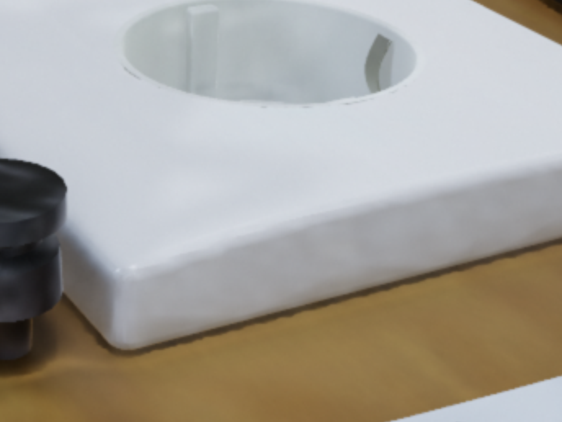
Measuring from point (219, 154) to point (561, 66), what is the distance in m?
0.06

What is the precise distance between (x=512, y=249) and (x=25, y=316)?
0.198 feet

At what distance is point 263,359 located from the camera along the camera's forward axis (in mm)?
155

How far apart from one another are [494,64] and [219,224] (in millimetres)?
59

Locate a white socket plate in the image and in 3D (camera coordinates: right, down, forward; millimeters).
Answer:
[198,198], at (-9, -1, 161)

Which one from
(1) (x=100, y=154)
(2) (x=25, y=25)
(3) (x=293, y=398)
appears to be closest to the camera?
(3) (x=293, y=398)

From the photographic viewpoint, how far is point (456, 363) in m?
0.16

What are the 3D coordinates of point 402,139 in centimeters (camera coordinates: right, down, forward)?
(1.4, -0.8, 17.5)

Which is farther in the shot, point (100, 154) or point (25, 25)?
point (25, 25)

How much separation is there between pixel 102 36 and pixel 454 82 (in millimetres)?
46

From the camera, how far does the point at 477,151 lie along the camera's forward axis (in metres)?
0.17

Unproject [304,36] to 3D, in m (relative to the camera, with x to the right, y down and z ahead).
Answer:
(0.003, -0.025, 0.218)

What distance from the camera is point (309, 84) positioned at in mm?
221

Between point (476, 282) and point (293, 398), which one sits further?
point (476, 282)

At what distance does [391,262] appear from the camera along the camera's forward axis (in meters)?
0.17

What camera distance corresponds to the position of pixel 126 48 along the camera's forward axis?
202 mm

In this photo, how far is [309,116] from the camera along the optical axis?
17.9 centimetres

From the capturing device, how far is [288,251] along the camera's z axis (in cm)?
15.9
